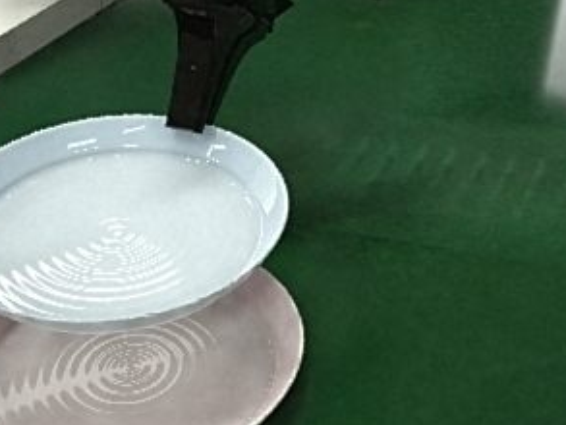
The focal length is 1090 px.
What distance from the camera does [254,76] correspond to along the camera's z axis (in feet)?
2.78

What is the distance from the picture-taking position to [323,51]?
0.88 metres

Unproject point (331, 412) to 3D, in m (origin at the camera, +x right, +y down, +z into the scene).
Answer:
(0.024, 0.098, 0.545)

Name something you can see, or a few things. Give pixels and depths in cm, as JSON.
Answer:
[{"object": "light blue plate", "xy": [58, 199], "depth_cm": 59.8}]

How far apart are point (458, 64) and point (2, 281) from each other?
439 millimetres

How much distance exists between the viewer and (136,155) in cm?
63.3

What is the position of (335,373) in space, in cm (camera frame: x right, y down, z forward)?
(2.7, 8.2, 56.8)

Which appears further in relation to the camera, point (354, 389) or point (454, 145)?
point (454, 145)

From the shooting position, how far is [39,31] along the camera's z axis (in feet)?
2.90

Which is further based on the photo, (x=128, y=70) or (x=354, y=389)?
(x=128, y=70)

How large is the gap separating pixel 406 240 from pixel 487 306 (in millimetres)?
74

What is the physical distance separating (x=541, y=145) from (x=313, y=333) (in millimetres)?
246

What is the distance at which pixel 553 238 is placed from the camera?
25.87 inches

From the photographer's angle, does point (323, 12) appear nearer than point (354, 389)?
No

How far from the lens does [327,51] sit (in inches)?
34.61

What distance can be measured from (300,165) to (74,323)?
279 mm

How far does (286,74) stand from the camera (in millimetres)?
848

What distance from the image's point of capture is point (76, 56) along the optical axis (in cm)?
88.7
